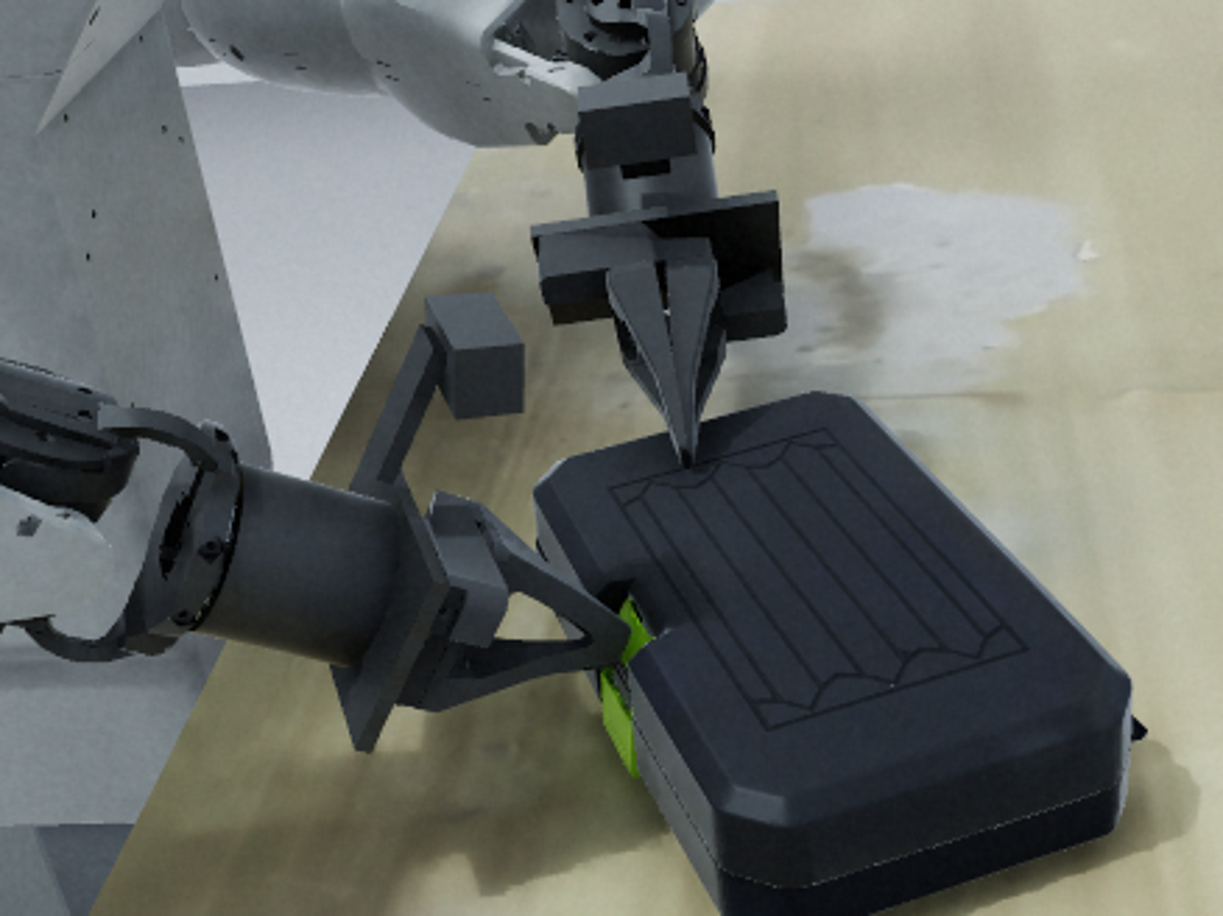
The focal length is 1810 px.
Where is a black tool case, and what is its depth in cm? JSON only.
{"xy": [880, 629], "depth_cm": 62.4}
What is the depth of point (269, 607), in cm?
56.8
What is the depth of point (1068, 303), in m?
0.953
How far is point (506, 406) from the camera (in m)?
0.569
